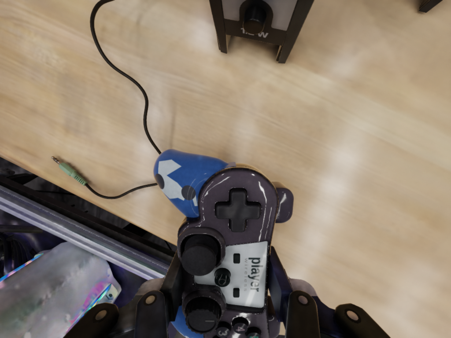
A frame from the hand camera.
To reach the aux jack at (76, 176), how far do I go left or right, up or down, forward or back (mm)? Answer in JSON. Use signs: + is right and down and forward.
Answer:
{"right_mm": -177, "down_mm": -38, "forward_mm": 81}
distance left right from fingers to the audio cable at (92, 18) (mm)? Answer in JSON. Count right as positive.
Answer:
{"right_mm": -110}
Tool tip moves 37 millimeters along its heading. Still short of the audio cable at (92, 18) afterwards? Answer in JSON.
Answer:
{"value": true}
